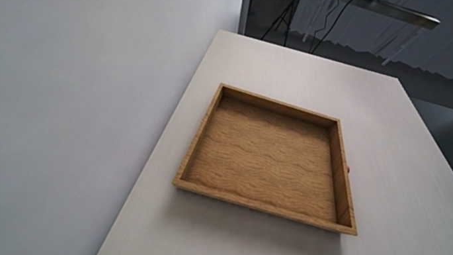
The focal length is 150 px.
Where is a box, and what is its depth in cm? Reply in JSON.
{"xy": [282, 146], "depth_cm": 32.5}
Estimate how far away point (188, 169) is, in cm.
25.6
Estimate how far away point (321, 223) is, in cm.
22.8
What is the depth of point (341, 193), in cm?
27.3
